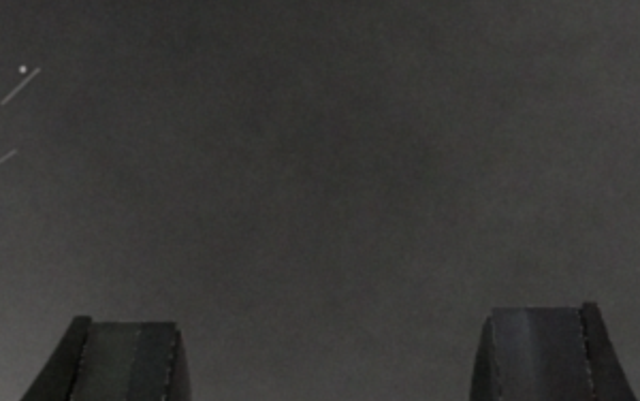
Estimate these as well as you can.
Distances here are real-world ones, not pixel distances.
Between the spot at (222, 329) and the spot at (350, 331), what's the distance? Roughly 31 millimetres in a straight line.
what depth is the spot at (222, 329) at I'd say 277 millimetres.
What distance separates the spot at (193, 263) from the camera? Somewhere near 272 millimetres.
is the camera less than 400 millimetres away from the spot at (474, 274) yes
Need the camera-distance difference: the spot at (350, 331) minus the spot at (594, 355). By about 153 millimetres.
What's the depth of the spot at (464, 370) in this frame? It's roughly 278 millimetres from the lens.
How far away from the viewer does the spot at (122, 82) sit? The depth is 259 millimetres.
